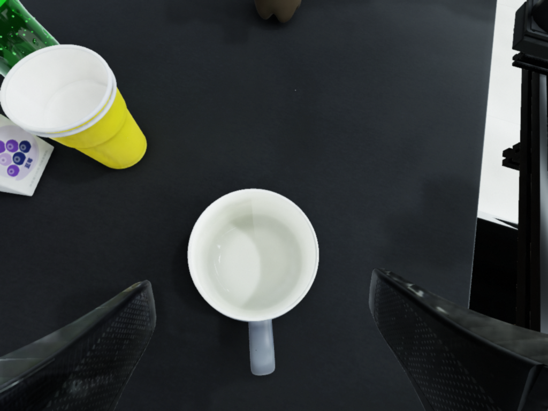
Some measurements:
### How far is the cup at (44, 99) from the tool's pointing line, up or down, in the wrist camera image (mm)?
Offset is 98 mm up.

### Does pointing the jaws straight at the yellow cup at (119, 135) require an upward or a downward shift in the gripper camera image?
Up, in the image.

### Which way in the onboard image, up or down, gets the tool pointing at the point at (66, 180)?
It's up.

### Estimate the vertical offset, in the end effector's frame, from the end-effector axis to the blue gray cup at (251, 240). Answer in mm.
Go 24 mm down.

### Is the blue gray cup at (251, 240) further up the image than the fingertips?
Yes.

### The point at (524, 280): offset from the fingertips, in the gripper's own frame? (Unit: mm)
Go 342 mm to the right, 113 mm down and 170 mm forward.

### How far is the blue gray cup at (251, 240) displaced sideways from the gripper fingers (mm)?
Should be 10 mm to the left.

